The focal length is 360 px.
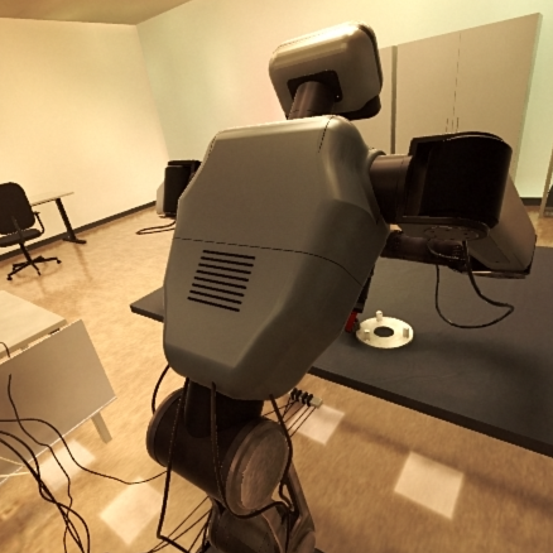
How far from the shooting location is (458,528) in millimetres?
1309

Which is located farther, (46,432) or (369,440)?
(369,440)

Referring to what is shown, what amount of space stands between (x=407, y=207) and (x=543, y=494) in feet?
5.119

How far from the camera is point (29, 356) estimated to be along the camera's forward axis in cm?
124.4

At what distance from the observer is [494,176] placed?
41.6 cm

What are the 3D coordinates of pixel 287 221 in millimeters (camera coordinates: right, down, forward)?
(13, -68, 457)

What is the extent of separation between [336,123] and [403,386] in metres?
0.550

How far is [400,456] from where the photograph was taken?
159.8 cm

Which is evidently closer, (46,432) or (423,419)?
(46,432)

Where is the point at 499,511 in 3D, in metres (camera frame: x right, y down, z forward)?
(0.827, 0.877, 1.347)

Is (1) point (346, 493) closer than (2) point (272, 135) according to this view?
No

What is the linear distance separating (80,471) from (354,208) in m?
1.957

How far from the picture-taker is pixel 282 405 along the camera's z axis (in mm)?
1951

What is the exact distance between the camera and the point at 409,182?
0.456 metres

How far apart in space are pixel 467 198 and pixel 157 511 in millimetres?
1685

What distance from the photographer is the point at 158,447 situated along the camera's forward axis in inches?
19.86

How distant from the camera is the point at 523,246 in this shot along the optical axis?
1.913 feet
